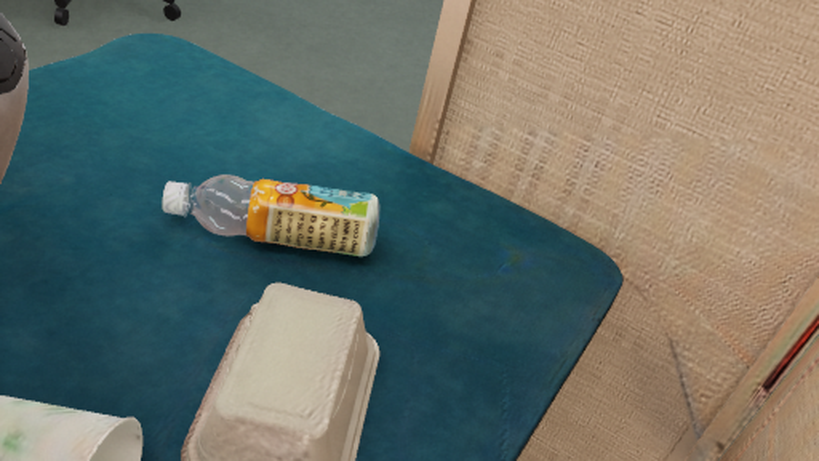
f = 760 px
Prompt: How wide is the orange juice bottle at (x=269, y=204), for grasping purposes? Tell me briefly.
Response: Looks like 5.6 cm.

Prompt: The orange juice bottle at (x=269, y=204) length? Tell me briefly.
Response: Around 18.7 cm long.

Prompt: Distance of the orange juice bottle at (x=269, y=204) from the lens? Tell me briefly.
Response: Estimated at 69.2 cm.

